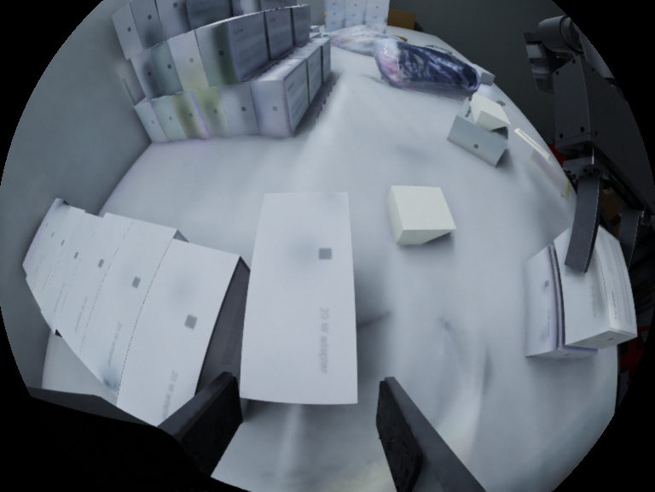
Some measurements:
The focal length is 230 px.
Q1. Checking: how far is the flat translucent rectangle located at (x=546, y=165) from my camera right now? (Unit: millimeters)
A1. approx. 281 mm

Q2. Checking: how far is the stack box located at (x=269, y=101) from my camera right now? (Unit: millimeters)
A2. approx. 226 mm

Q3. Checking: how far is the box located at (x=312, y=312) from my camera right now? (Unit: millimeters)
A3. approx. 86 mm

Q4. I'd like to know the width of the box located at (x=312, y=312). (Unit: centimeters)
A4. approx. 4.4 cm

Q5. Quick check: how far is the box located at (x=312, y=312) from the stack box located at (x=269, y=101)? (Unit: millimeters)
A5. approx. 249 mm

